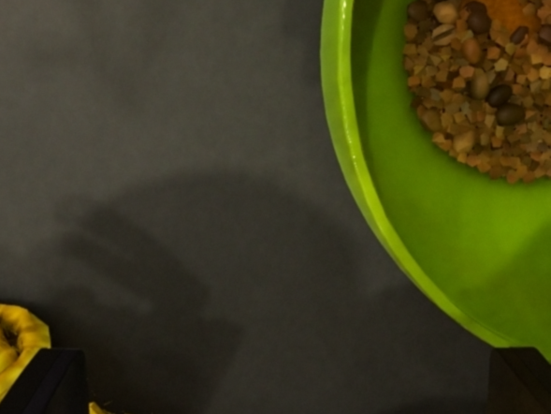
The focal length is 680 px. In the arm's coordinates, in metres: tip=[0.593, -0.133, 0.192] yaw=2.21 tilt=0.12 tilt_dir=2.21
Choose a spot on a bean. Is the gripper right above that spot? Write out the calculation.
Bean: pixel (480, 90)
Spot straight below the gripper: (226, 214)
Offset right in the picture ≈ 0.091 m
Offset up in the picture ≈ 0.047 m
Picture right, in the arm's axes = (cos(yaw), sin(yaw)) = (cos(2.21), sin(2.21)) = (-0.597, 0.803)
Picture up, in the arm's axes = (-sin(yaw), cos(yaw)) = (-0.803, -0.597)
Move = offset right × picture right + offset up × picture up = 0.091 × (-0.597, 0.803) + 0.047 × (-0.803, -0.597) = (-0.092, 0.045) m
Goal = tip + move = (0.593, -0.133) + (-0.092, 0.045) = (0.501, -0.088) m
Length of the move = √((-0.092)² + 0.045²) = 0.102 m
Lined up (within 0.02 m)? 0.102 ≥ 0.02, so no
